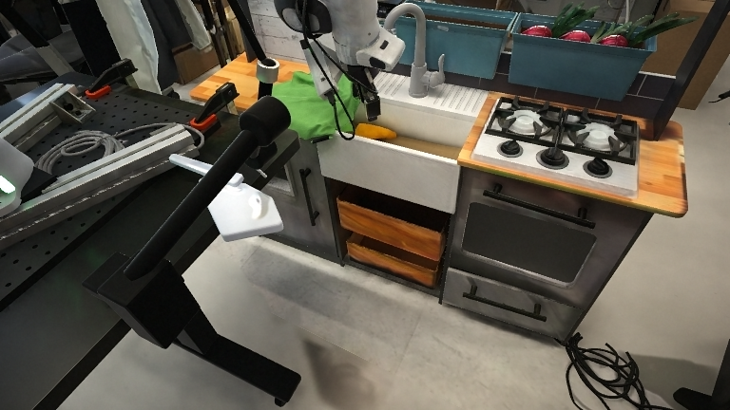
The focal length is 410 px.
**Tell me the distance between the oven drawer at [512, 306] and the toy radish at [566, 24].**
roughly 680 mm

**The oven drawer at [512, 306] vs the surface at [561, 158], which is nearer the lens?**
the surface at [561, 158]

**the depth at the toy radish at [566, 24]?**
roughly 818 mm

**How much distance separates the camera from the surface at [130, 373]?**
roughly 1131 mm

